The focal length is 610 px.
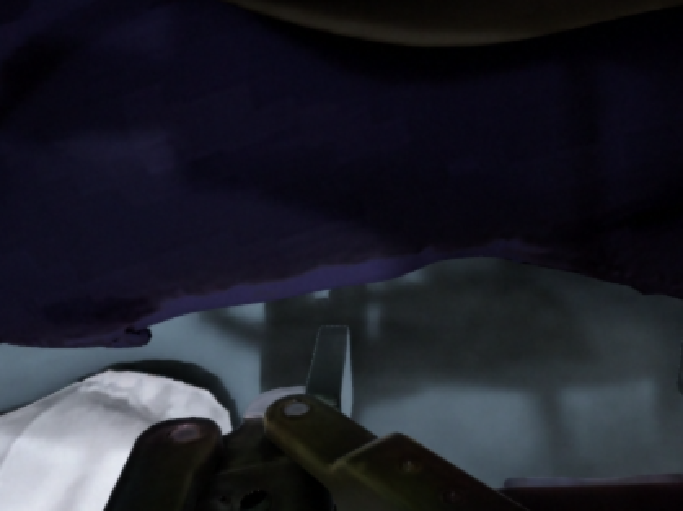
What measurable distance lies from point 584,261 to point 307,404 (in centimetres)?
6.5

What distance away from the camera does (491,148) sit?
12.0cm

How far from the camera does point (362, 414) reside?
184mm

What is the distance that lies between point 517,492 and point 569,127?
0.07 m

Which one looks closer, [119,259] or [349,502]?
[349,502]

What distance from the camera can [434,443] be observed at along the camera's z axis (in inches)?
7.10

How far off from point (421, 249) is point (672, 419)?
10.0cm

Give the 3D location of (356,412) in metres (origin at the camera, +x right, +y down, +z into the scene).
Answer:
(0.005, 0.048, 0.184)

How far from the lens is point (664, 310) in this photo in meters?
0.17

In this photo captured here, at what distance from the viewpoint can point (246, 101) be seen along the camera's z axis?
4.54 inches

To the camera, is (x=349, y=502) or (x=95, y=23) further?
(x=95, y=23)

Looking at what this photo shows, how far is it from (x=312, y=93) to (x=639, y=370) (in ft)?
0.41

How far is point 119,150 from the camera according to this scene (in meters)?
0.11

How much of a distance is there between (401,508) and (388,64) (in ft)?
0.27

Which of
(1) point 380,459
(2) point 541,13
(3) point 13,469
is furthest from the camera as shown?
(3) point 13,469

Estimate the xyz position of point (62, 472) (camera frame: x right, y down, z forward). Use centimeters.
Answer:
(-7.9, 6.2, 18.2)

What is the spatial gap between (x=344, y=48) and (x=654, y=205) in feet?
0.24

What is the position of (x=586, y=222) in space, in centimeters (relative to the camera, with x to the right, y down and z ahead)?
(5.2, -0.7, 12.4)

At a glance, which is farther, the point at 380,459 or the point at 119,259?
the point at 119,259

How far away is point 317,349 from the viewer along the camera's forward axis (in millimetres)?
141

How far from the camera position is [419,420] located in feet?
0.59

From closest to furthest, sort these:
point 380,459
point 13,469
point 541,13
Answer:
point 380,459, point 541,13, point 13,469

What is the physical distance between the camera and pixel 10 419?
0.19 m
